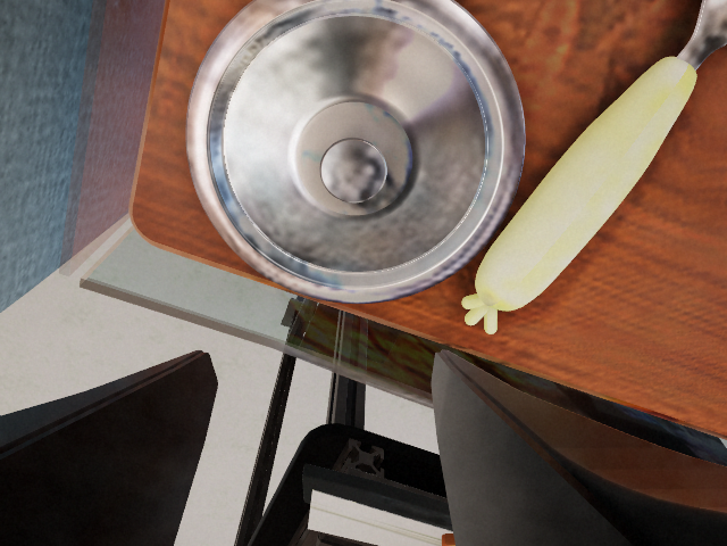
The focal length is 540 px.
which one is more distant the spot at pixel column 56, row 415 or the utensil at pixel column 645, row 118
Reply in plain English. It's the utensil at pixel column 645, row 118.
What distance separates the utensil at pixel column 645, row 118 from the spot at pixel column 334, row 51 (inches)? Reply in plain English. Around 3.4 inches, point to point.
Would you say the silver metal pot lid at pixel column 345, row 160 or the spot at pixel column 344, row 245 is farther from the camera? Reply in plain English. I'd go with the spot at pixel column 344, row 245.
